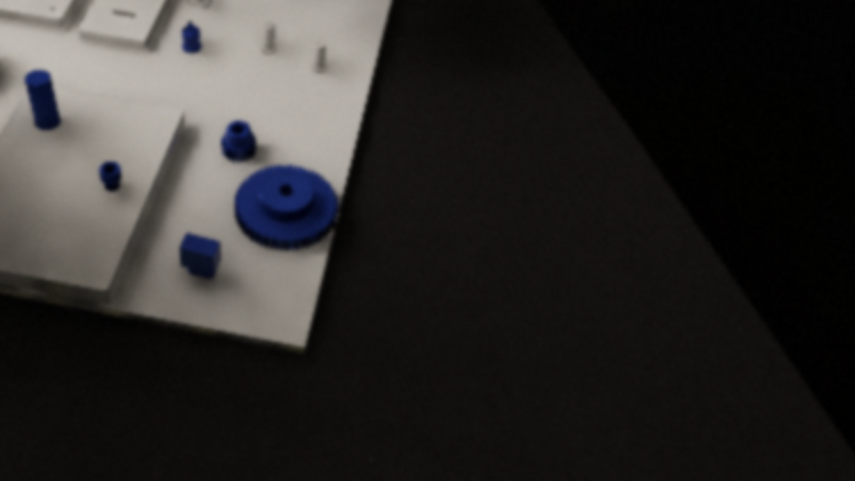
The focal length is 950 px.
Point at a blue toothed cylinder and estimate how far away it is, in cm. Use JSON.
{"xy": [242, 135], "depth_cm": 59.9}
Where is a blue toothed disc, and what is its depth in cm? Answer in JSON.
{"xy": [270, 210], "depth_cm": 56.5}
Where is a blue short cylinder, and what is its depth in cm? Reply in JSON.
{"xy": [39, 94], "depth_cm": 58.2}
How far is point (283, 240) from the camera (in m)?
0.562
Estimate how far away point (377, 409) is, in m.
0.510
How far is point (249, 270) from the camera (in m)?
0.557
